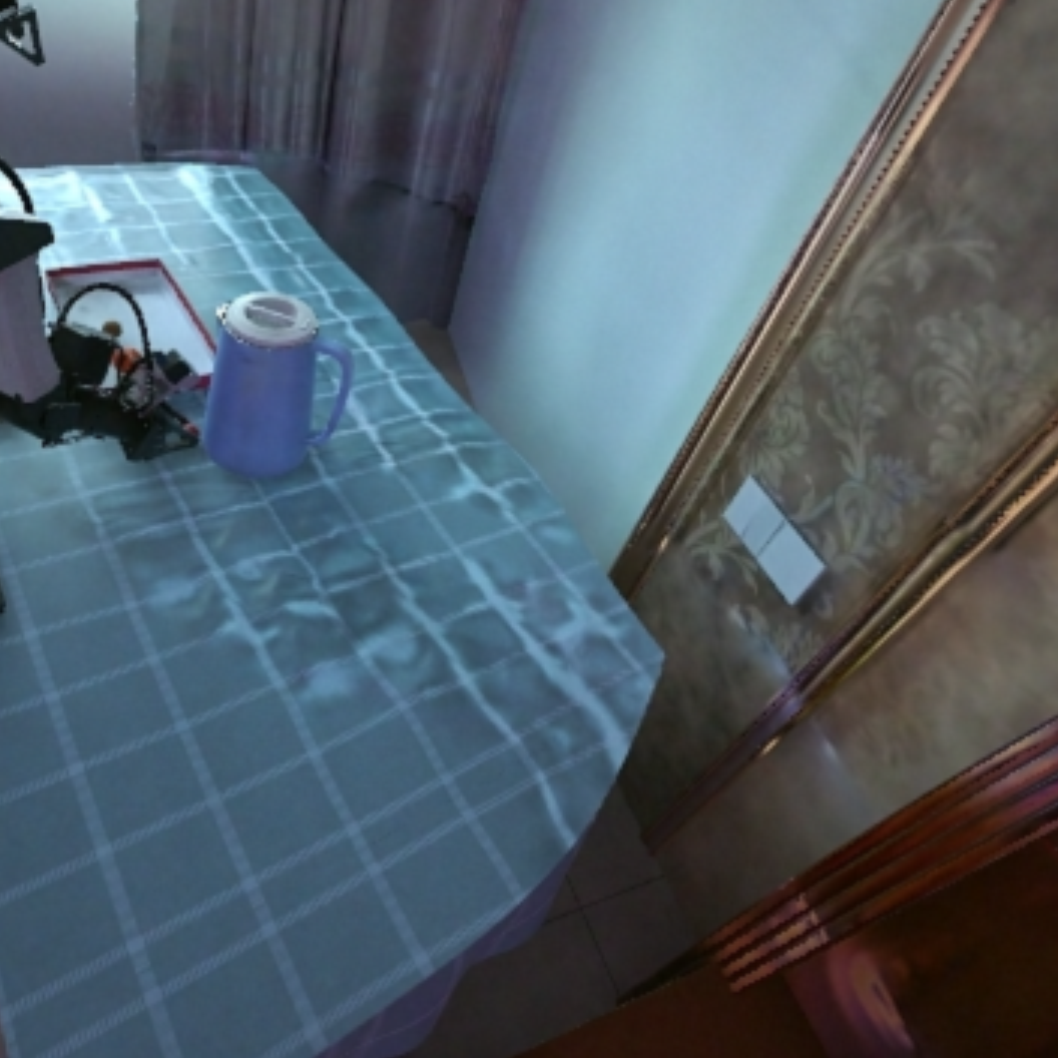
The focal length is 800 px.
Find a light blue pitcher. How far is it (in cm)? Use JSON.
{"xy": [269, 362], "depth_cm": 99.1}
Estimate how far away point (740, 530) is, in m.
1.182
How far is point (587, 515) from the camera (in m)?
1.643
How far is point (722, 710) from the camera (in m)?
1.279
